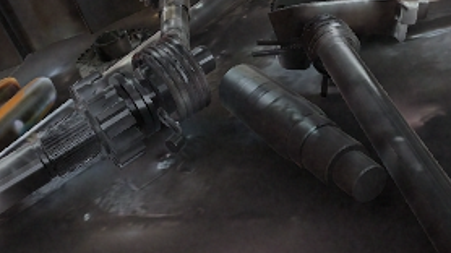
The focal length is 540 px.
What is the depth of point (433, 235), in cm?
15.7
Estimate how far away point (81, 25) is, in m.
0.44
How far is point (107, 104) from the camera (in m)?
0.24
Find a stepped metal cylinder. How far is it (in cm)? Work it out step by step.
Position in the image: (322, 148)
Opposite edges: (286, 158), (319, 108)
Size in pixels = √((319 − 286)² + (158 − 108)²) = 60 px
True size ≈ 2.3 cm
Depth = focal length × true size ÷ size in pixels = 540 × 2.3 ÷ 60 = 20.7 cm
